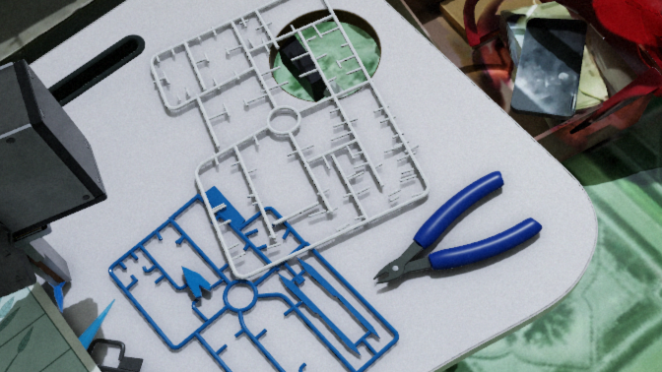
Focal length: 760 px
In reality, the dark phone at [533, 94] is seven centimetres wide.
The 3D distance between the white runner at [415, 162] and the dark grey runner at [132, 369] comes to twenty-four centimetres.
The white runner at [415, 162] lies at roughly fifty-five centimetres from the camera.
